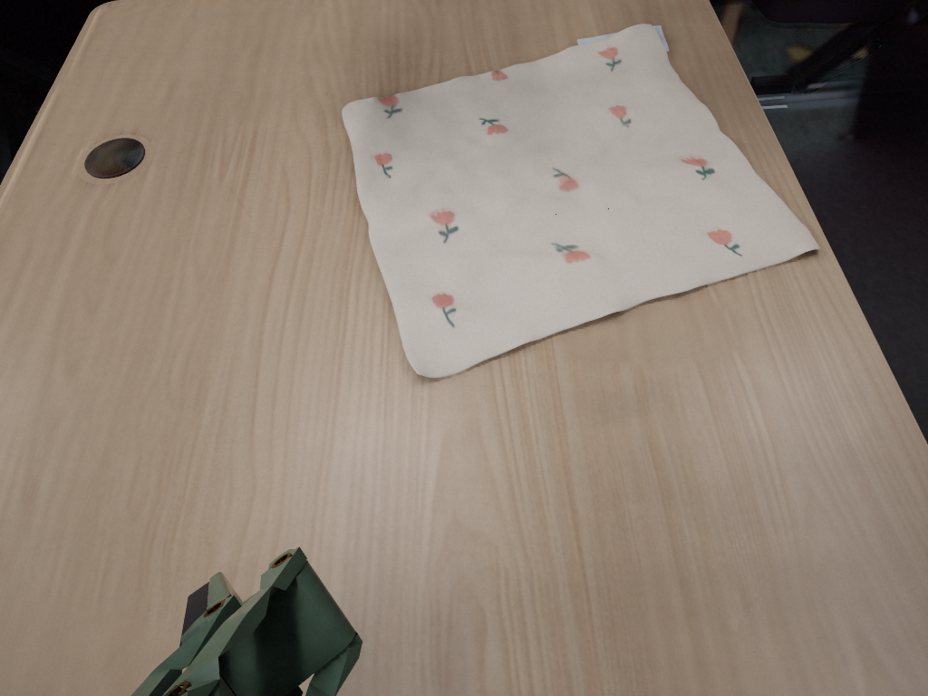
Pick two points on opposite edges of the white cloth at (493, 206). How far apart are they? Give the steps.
Actual size ≈ 27.6 cm
Opposite edges: (372, 248), (719, 130)
Size in pixels = sqrt((719 - 372)^2 + (248 - 130)^2) = 367 px
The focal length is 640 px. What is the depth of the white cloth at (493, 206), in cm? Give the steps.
Depth = focal length * actual size / size in pixels = 640 * 27.6 / 367 = 48.1 cm
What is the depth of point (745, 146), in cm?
47.9
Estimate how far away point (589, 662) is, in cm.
29.2
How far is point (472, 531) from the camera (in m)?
0.329
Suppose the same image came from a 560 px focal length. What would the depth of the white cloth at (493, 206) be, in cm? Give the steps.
Depth = focal length * actual size / size in pixels = 560 * 27.6 / 367 = 42.1 cm
